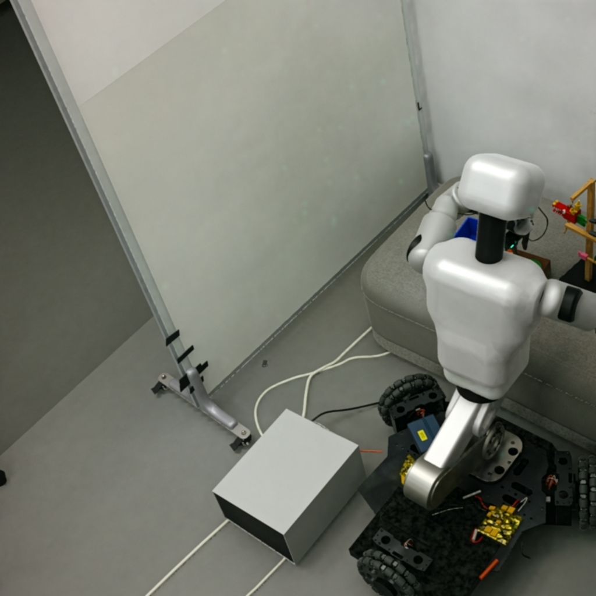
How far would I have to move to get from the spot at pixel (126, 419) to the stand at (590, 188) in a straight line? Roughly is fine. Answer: approximately 1.6 meters
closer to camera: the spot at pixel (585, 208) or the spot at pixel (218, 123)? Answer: the spot at pixel (218, 123)
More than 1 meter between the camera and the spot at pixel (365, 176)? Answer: yes
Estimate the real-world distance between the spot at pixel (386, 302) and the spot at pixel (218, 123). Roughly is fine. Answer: approximately 0.7 meters
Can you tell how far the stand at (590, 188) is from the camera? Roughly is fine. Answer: approximately 2.5 meters
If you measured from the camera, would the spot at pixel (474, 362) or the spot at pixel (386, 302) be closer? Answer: the spot at pixel (474, 362)
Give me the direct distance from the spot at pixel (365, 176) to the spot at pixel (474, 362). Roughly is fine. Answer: approximately 1.1 meters
